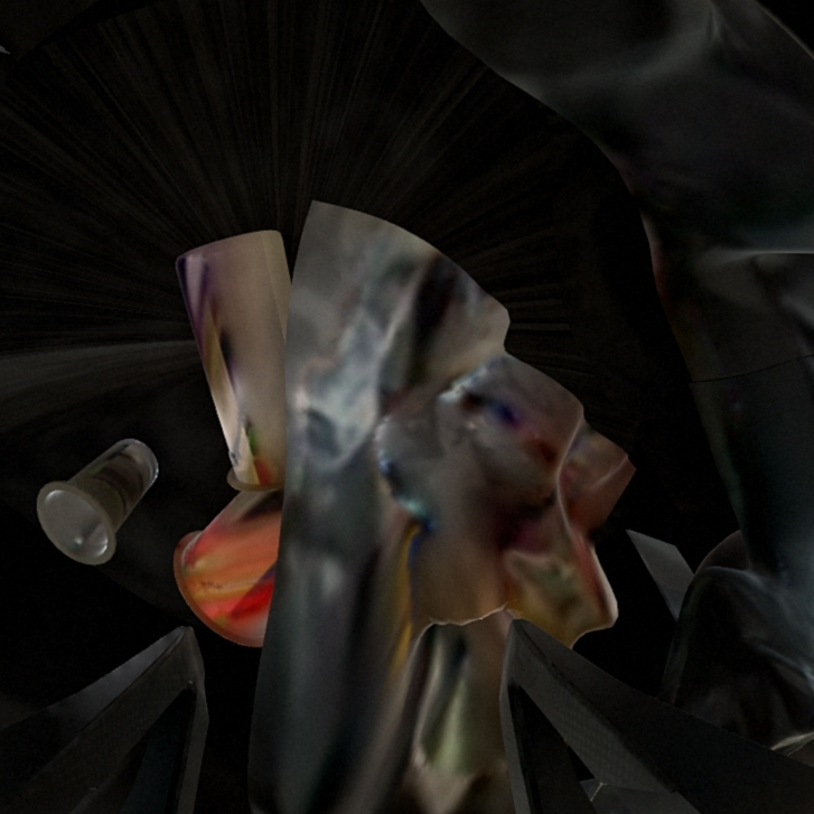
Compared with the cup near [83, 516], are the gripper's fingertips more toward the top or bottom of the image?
bottom
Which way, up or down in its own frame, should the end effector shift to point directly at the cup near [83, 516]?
down
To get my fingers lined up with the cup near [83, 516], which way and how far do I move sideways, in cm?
left 11.7
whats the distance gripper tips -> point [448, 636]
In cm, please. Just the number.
8.6
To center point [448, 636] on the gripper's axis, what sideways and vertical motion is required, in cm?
right 3.7; down 5.1
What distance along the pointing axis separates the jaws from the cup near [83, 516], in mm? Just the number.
93
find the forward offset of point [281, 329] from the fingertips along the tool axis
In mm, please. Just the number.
82
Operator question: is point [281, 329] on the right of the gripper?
no
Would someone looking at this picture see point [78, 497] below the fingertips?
no
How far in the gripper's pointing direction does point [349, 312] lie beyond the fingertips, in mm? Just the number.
52
